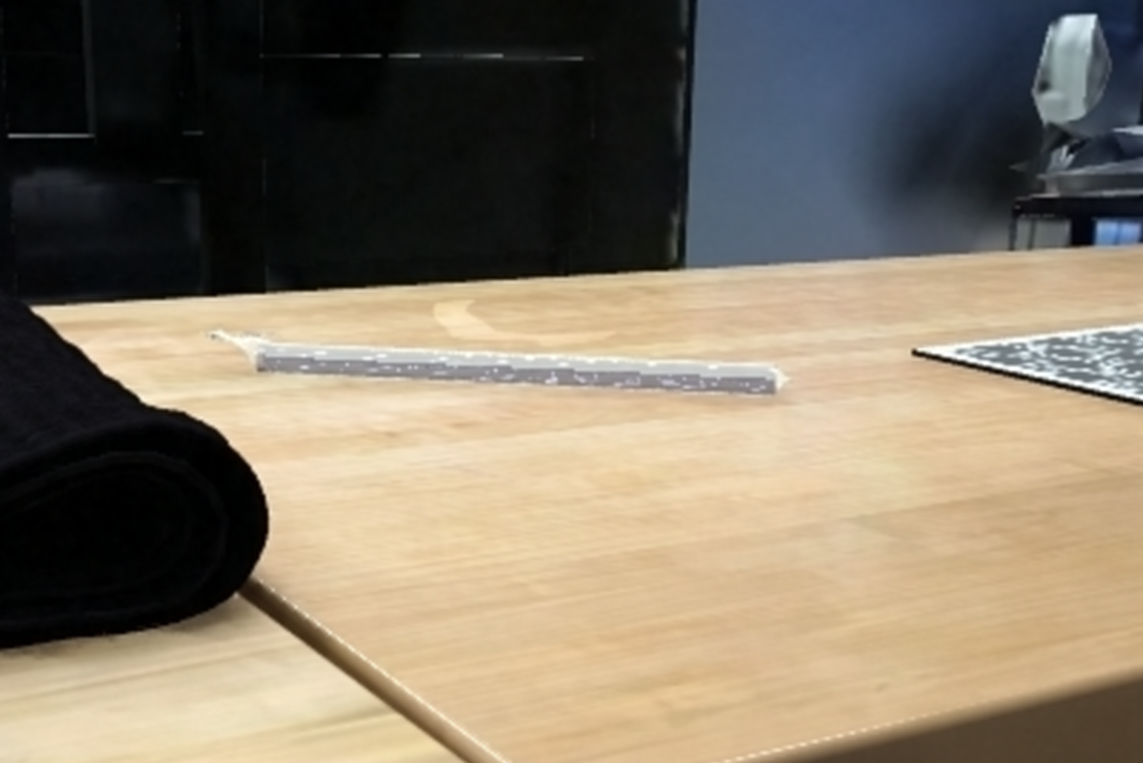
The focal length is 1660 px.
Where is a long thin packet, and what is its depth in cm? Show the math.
Pixel: (681, 375)
Endpoints: (243, 351), (782, 385)
Size in the image = sqrt((782 - 243)**2 + (385 - 351)**2) = 540 px
Actual size ~ 21.8 cm
Depth = focal length * actual size / size in the image = 1660 * 21.8 / 540 = 67.0 cm
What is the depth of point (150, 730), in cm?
33.8
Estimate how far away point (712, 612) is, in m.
0.413
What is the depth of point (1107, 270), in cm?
108.2
